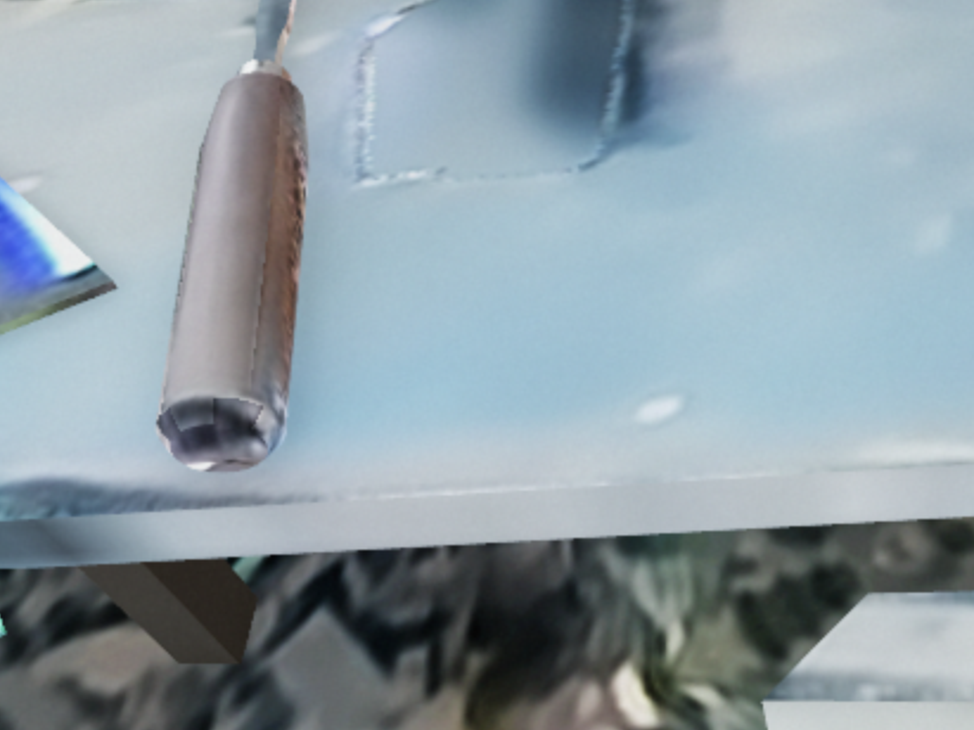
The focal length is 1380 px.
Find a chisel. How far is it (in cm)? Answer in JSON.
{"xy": [254, 171], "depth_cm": 41.6}
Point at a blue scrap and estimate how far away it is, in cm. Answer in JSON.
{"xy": [3, 287], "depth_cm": 43.6}
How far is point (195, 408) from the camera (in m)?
0.363
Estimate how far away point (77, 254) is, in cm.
44.1
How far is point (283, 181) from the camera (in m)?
0.420
